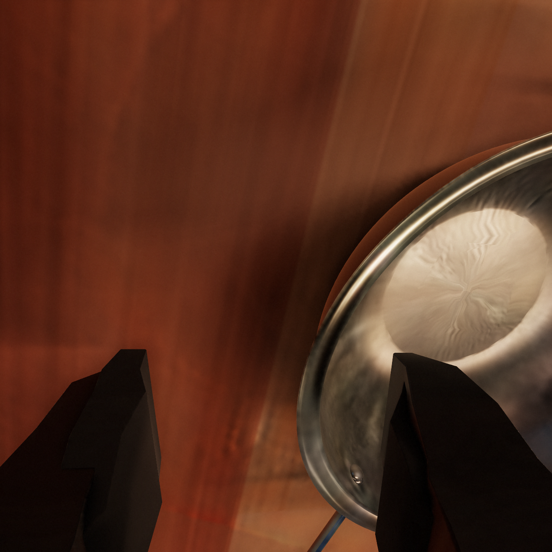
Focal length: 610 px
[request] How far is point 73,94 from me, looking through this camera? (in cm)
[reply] 9.7
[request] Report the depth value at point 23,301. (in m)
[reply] 0.113
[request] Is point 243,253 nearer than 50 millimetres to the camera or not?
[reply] No.
